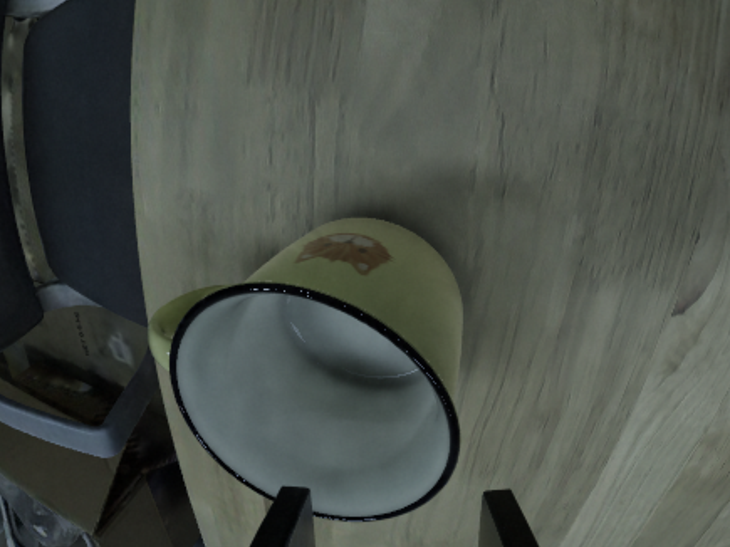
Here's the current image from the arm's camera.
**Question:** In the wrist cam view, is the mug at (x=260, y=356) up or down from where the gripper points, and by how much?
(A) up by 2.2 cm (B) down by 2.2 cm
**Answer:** (A) up by 2.2 cm

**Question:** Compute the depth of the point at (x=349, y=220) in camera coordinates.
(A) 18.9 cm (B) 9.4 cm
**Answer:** (A) 18.9 cm

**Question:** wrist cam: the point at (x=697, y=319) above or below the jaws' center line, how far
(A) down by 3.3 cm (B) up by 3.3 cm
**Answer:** (B) up by 3.3 cm

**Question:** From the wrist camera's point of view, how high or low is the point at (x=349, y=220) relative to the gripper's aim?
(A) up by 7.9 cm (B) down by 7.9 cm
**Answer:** (A) up by 7.9 cm

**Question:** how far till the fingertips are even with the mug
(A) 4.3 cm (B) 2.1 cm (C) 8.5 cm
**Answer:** (C) 8.5 cm

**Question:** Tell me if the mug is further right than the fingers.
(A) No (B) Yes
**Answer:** (A) No

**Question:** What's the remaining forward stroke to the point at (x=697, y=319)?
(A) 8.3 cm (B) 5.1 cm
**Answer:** (A) 8.3 cm

